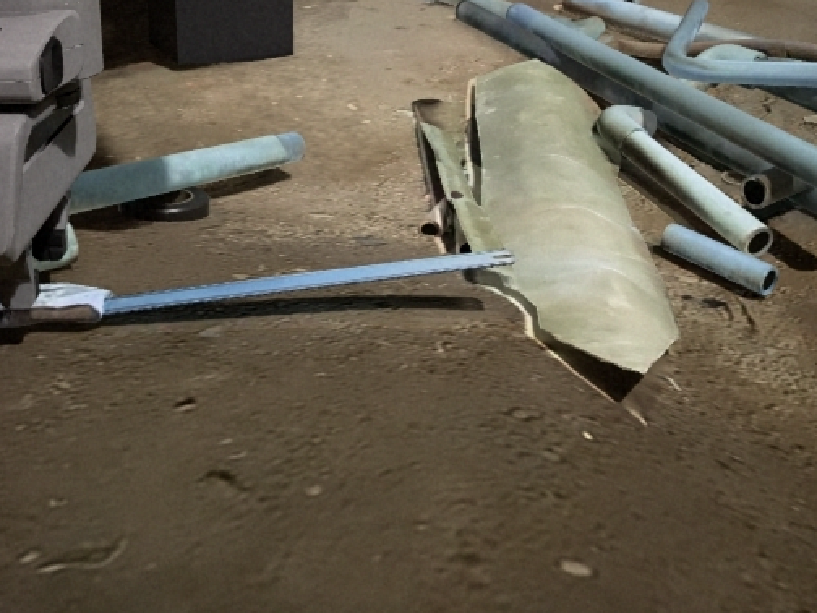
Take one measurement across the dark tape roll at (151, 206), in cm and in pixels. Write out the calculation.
Real span ≈ 6.6 cm
Edge pixels: (121, 212), (208, 201)
Apparent span = √((208 - 121)² + (212 - 201)²) = 88 px
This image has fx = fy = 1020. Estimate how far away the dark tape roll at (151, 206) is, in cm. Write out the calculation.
Depth = focal length · real span / apparent span = 1020 · 6.6 / 88 = 76.5 cm
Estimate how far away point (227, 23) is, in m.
1.195
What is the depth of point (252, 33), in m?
1.213
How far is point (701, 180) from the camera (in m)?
0.902
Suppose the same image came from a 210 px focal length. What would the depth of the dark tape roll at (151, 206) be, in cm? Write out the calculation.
Depth = focal length · real span / apparent span = 210 · 6.6 / 88 = 15.8 cm
